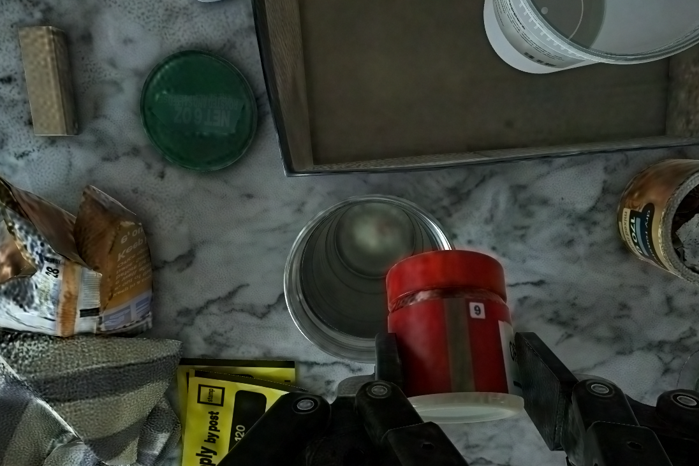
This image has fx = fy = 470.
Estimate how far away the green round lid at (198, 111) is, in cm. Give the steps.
True span: about 8.8 cm
Edge pixels: (198, 50), (198, 170)
Apparent span = 170 - 50 = 120 px
Depth = focal length * true span / apparent span = 470 * 8.8 / 120 = 34.5 cm
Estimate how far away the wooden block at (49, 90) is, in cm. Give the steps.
True span: about 7.6 cm
Edge pixels: (40, 26), (56, 135)
Apparent span = sqrt((56 - 40)^2 + (135 - 26)^2) = 110 px
Depth = focal length * true span / apparent span = 470 * 7.6 / 110 = 32.5 cm
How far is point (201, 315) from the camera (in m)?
0.398
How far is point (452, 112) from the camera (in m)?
0.355
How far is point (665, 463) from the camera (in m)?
0.086
